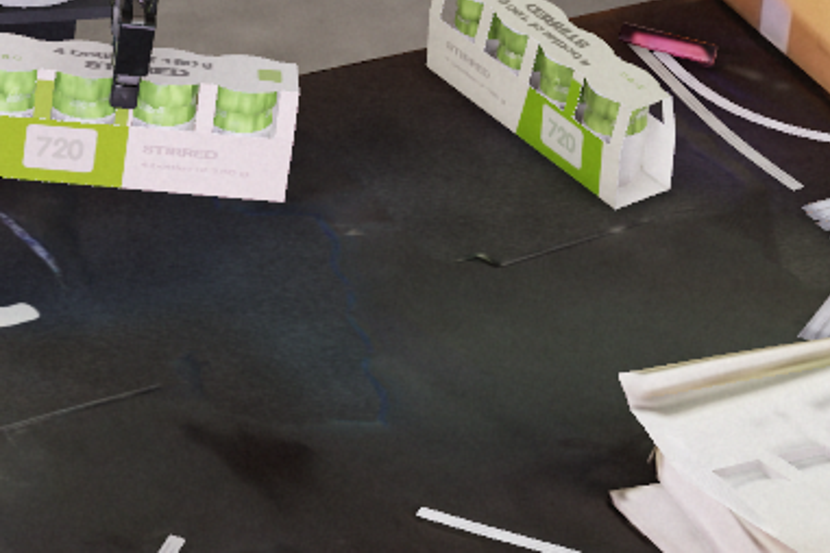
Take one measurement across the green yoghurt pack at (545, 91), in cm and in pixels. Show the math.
Actual size ≈ 11.4 cm
Edges: (515, 132), (590, 33)
Size in pixels = √((590 - 515)² + (132 - 33)²) = 124 px
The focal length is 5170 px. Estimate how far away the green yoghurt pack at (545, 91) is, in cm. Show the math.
Distance = focal length · actual size / size in pixels = 5170 · 11.4 / 124 = 475.3 cm
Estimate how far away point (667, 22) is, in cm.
471.3
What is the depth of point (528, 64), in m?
4.45
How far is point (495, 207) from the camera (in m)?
4.38
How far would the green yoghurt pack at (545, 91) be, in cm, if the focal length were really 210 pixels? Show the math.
Distance = focal length · actual size / size in pixels = 210 · 11.4 / 124 = 19.3 cm
